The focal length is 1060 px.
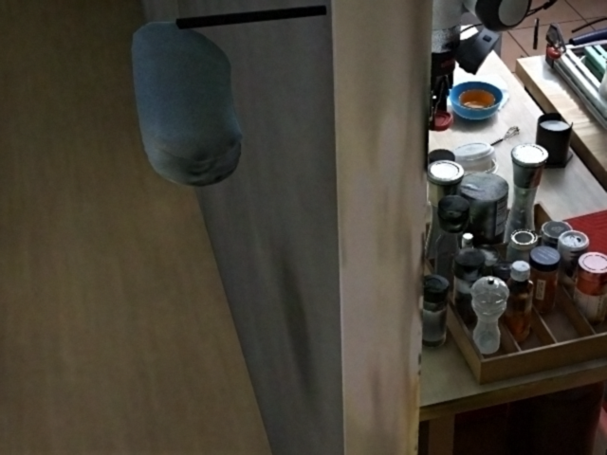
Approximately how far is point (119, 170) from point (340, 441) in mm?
2337

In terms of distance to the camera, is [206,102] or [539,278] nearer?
[206,102]

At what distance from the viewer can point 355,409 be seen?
1562 millimetres

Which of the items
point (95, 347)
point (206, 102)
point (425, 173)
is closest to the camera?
point (206, 102)

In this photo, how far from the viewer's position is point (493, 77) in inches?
94.77

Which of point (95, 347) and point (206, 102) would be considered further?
point (95, 347)

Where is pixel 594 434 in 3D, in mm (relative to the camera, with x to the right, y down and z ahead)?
(538, 384, 1956)

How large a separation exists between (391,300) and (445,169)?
1.306 ft

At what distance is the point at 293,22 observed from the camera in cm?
141.4

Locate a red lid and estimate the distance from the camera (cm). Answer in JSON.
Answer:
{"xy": [446, 118], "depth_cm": 215.5}

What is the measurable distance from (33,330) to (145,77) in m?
2.153

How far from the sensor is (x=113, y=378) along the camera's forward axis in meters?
2.963

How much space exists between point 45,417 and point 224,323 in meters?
0.582

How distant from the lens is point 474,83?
2.319 meters

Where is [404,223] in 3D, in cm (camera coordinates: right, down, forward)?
(13.2, -0.6, 137.6)

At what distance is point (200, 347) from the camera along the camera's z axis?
305.0cm

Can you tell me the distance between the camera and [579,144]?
230.0 centimetres

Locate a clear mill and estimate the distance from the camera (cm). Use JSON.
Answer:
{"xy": [487, 334], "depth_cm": 166.6}

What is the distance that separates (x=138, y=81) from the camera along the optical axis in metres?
1.142
